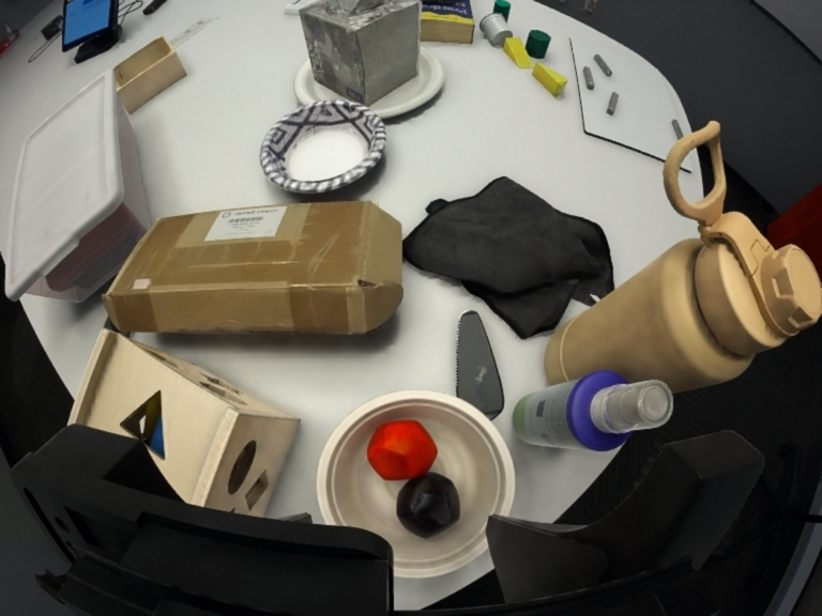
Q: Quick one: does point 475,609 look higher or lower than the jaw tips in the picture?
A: lower
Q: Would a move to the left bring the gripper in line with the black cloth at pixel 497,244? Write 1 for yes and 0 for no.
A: 0
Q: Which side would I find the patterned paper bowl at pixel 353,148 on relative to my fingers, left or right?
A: left
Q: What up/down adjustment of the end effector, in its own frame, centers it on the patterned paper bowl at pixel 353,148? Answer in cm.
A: 19.5 cm up
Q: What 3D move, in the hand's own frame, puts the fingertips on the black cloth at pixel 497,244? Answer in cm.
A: 9.5 cm to the right, 8.6 cm up, 24.6 cm forward
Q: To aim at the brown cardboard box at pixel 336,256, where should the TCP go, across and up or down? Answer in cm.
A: 5.1 cm to the left, 8.3 cm up
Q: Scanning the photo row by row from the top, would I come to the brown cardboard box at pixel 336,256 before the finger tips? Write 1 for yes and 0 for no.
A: 1
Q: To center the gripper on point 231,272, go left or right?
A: left
